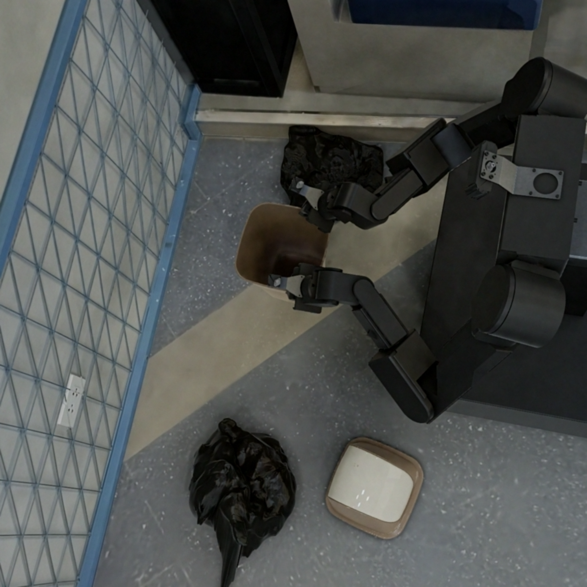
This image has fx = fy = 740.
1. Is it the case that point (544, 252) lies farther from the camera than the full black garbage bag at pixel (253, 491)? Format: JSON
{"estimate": false}
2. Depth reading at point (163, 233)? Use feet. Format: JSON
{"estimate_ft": 7.0}
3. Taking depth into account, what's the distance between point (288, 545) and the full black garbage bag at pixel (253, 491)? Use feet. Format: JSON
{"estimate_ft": 0.6}
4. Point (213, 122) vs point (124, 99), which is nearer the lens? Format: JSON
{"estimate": "point (124, 99)"}
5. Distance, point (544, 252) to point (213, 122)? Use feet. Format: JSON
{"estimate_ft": 4.1}
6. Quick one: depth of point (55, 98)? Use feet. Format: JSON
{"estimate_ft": 4.9}
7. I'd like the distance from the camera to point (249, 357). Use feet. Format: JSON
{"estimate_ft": 6.6}
